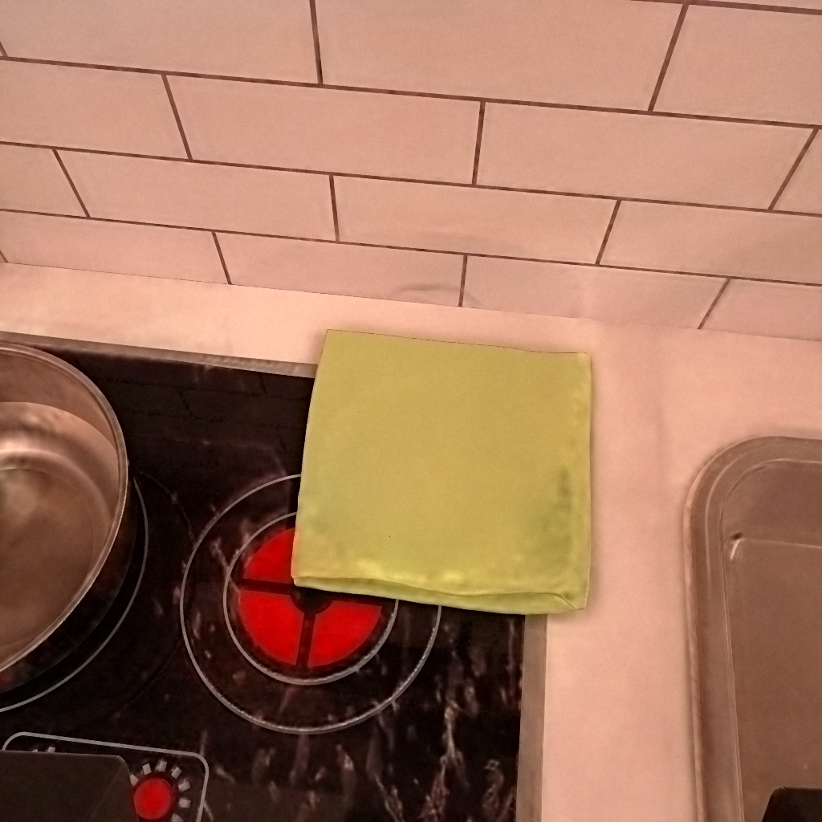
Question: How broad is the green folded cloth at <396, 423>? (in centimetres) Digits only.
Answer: 10.7

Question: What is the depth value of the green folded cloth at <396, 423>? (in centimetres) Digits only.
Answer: 31.2

